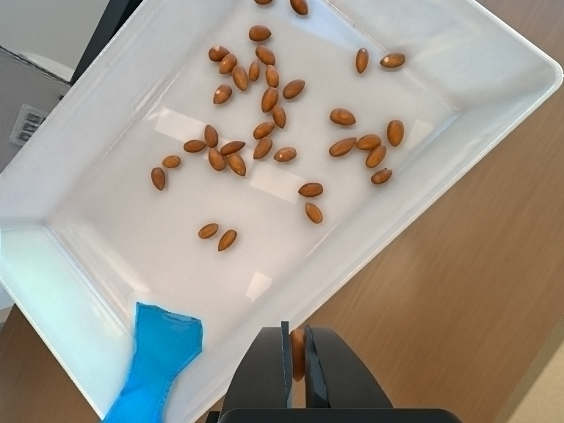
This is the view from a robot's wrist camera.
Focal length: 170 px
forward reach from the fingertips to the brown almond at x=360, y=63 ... 0.05 m
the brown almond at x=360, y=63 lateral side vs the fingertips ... right
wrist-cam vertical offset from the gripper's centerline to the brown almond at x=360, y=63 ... up by 0.19 m
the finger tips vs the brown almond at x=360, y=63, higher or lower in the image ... lower
